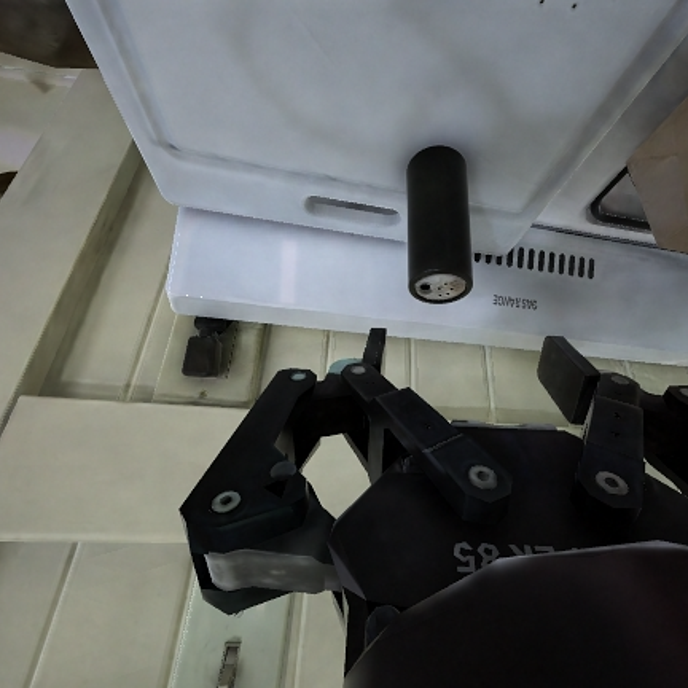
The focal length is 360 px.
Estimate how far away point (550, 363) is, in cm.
15.2
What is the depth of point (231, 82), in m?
0.19
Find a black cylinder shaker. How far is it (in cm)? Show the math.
Location: (427, 206)
Opposite edges: (438, 145), (440, 304)
Size in pixels = √((440 - 438)² + (304 - 145)²) = 159 px
Physical size ≈ 9.9 cm
Distance from the camera = focal length · physical size / size in pixels = 360 · 9.9 / 159 = 22.4 cm
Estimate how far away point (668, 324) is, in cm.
36.9
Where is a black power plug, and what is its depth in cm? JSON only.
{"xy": [206, 344], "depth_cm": 30.4}
